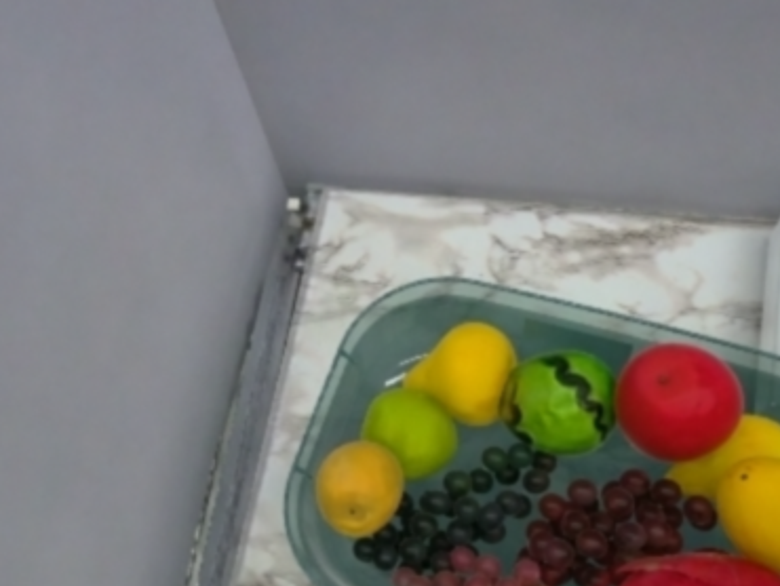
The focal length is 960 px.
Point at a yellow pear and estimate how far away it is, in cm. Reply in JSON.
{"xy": [477, 346], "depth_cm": 67.5}
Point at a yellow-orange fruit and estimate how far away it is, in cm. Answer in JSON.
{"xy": [359, 506], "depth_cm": 64.1}
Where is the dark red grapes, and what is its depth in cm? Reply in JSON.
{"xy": [658, 538], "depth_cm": 62.1}
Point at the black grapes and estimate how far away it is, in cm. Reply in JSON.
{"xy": [513, 504], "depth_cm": 65.6}
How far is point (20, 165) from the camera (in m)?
0.468
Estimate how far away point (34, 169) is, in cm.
48.2
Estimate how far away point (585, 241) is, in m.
0.784
